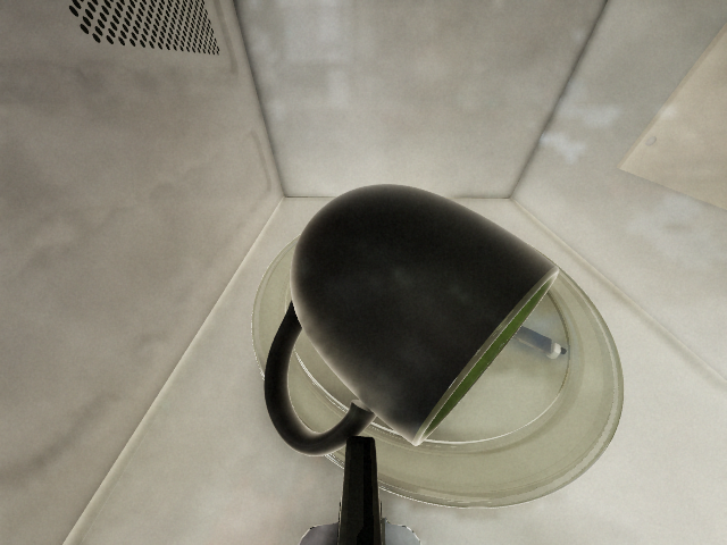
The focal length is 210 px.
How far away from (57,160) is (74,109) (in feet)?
0.08

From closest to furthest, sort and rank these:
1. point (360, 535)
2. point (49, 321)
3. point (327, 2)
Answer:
point (360, 535) < point (49, 321) < point (327, 2)

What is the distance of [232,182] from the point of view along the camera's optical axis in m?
0.20

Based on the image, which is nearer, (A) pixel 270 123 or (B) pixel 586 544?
(B) pixel 586 544

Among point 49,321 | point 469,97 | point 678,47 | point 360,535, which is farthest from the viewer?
point 469,97

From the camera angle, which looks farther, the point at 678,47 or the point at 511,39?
the point at 511,39

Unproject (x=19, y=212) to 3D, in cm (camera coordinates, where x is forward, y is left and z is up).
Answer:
(7.4, 12.0, 2.1)

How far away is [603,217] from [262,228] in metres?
0.35

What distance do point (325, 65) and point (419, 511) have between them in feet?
1.18

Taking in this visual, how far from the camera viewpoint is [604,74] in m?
0.20

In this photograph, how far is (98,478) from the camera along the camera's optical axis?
9.7 centimetres

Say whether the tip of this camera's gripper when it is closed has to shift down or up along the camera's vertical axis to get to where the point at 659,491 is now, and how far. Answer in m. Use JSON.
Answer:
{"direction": "down", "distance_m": 0.025}

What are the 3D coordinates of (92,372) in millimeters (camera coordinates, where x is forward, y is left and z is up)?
(97, 123, -46)

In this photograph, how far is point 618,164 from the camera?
187mm

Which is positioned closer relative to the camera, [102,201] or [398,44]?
[102,201]

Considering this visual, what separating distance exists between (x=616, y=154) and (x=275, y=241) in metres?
0.34

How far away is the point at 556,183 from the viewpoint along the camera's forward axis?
24.9cm

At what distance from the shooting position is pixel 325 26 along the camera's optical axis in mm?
208

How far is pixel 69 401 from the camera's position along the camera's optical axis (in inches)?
3.51

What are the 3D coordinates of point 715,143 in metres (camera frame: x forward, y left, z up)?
(0.136, -0.224, 0.082)

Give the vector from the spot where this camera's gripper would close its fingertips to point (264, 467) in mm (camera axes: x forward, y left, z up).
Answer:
(14, 49, -19)

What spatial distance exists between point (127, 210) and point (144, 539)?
0.489ft

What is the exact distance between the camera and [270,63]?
22.5 centimetres

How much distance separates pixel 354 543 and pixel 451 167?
0.35 metres

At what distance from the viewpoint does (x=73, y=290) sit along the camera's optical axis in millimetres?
90

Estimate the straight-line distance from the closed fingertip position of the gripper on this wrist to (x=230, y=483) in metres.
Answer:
0.07

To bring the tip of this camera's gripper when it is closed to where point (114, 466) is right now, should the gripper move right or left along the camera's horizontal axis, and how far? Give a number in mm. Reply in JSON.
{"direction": "left", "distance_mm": 120}
